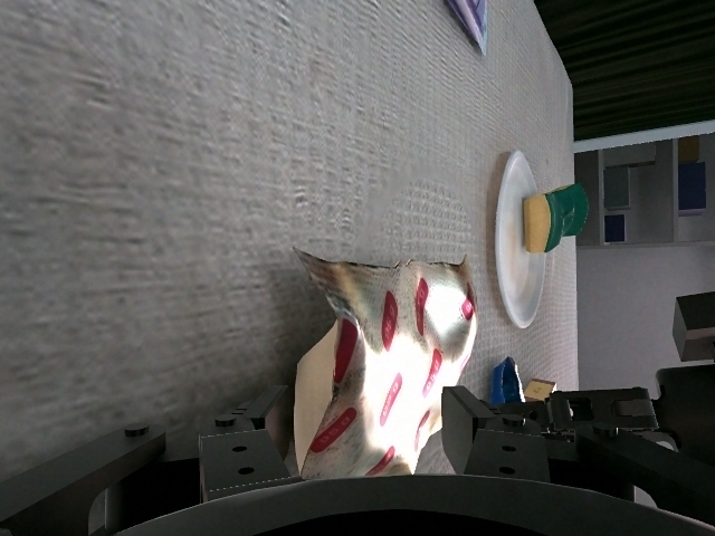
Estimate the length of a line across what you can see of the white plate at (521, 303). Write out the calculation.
True span ≈ 17.4 cm
Opposite edges: (520, 151), (520, 328)
Span in the image = 328 - 151 = 177 px
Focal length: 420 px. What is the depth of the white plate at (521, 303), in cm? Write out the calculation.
Distance = focal length × true span / span in the image = 420 × 17.4 / 177 = 41.3 cm
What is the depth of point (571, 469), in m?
0.09
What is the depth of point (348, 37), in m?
0.20
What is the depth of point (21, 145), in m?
0.10
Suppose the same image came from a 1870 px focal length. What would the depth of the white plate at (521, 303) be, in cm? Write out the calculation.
Distance = focal length × true span / span in the image = 1870 × 17.4 / 177 = 183.8 cm
